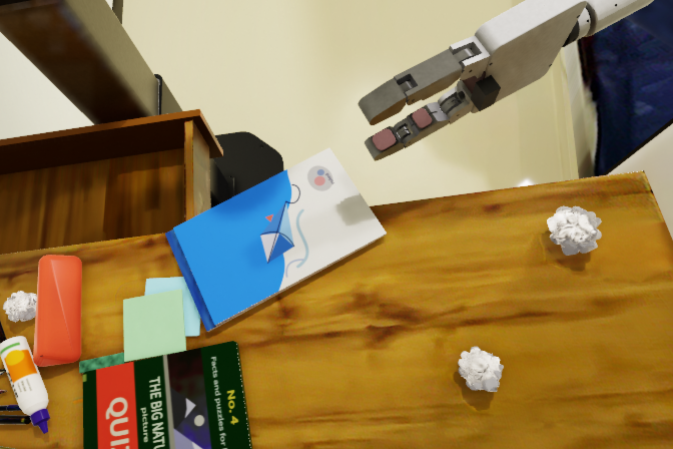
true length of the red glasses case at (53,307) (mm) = 166
